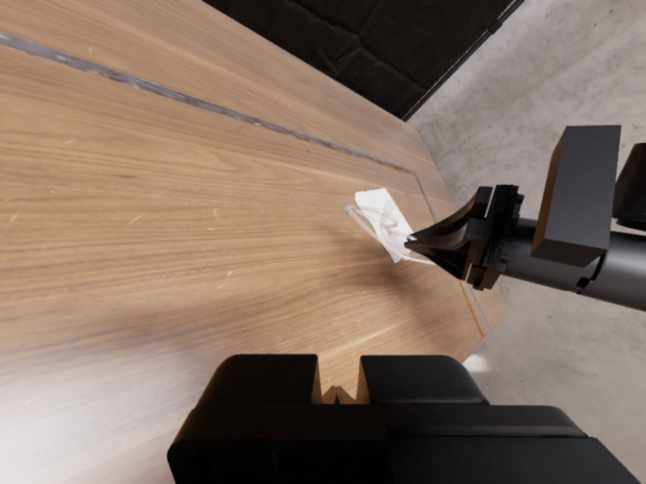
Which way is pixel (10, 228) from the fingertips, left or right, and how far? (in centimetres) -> About 23.2 centimetres to the left, I think.
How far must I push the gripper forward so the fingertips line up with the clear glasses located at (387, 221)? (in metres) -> Around 0.185 metres to go.
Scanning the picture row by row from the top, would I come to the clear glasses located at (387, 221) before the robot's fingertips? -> Yes.
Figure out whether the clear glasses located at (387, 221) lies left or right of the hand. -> I'd say right.
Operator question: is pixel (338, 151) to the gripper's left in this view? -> No
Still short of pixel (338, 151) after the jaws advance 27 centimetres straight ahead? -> Yes
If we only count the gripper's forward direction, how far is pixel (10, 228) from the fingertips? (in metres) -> Estimated 0.049 metres.
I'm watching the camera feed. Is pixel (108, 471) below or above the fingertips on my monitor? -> In the photo, pixel (108, 471) is below the fingertips.
